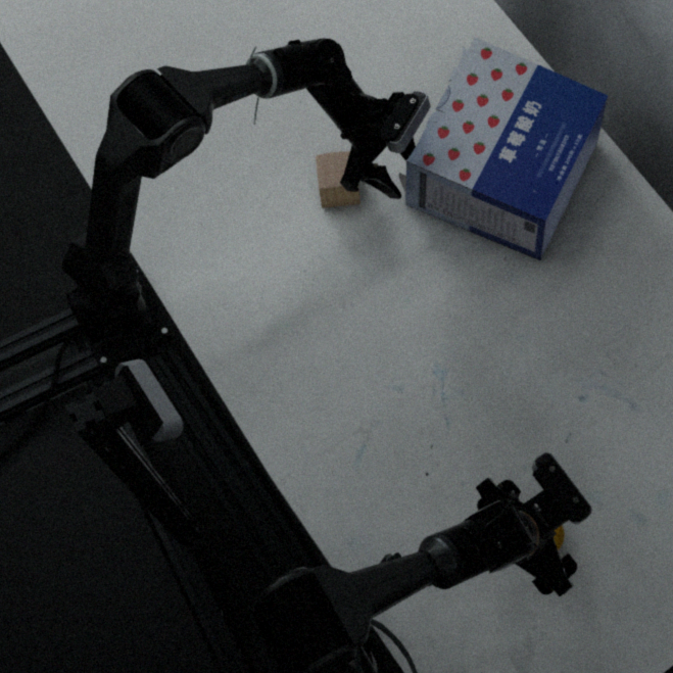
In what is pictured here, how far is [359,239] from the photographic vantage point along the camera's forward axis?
5.630 feet

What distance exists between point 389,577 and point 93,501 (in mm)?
635

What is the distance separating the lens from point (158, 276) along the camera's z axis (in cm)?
171.2

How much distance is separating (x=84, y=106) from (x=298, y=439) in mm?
644

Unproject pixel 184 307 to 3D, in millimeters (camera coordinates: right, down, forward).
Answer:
(-220, -41, 1691)

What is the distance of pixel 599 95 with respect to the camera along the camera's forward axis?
1638 millimetres

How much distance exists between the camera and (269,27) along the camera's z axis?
1868mm

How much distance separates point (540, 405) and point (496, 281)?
20.2 centimetres

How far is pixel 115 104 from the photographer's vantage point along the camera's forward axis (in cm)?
134.0

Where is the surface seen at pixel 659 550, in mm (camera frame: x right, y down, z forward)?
(436, 290, 1514)

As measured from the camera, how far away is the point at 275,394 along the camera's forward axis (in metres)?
1.632

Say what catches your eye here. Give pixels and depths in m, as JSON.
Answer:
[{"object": "cardboard box", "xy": [524, 171], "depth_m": 1.599}]

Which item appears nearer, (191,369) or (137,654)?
(137,654)

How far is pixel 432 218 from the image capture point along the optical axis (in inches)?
67.82

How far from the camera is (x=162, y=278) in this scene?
5.613 ft

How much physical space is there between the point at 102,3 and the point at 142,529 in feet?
2.843

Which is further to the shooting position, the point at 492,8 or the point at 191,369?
the point at 492,8
